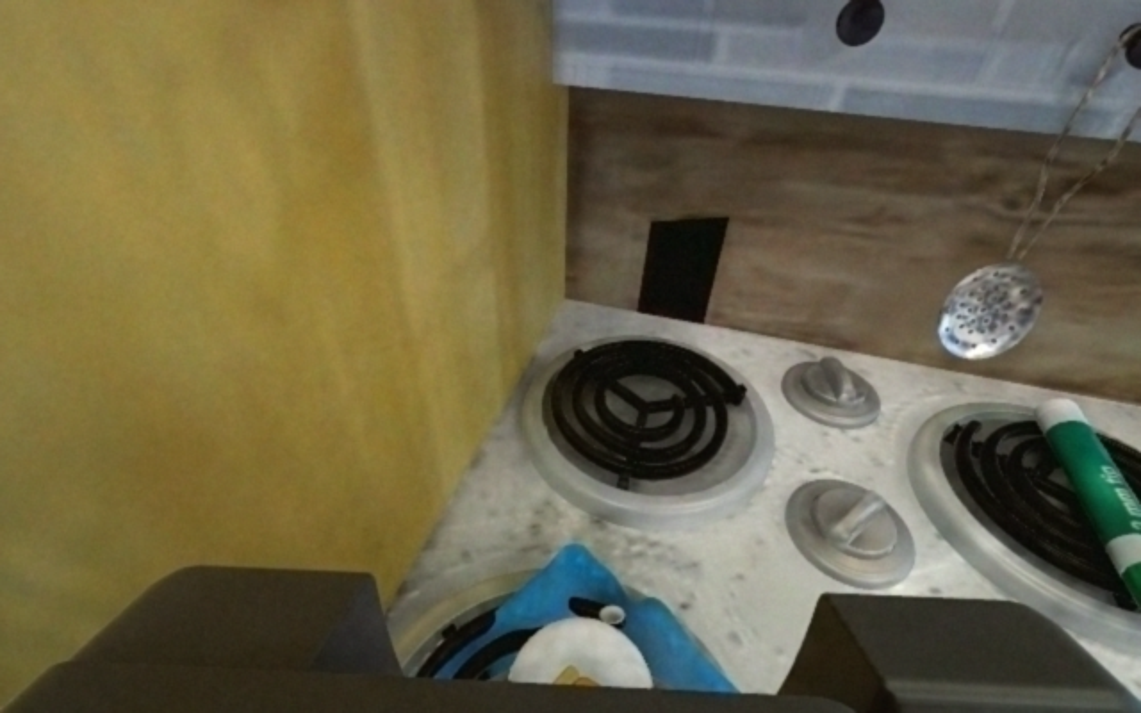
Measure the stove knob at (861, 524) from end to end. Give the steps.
Physical span ~ 3.5 cm
Endpoints: (812, 524), (894, 524)
Apparent span = 894 - 812 = 82 px
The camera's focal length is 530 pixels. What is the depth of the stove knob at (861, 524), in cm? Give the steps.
Distance = focal length * physical span / apparent span = 530 * 3.5 / 82 = 22.6 cm
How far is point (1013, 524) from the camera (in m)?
0.226
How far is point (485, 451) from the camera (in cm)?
27.3
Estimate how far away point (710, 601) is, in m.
0.215
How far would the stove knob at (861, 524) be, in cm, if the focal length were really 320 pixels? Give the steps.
Distance = focal length * physical span / apparent span = 320 * 3.5 / 82 = 13.7 cm
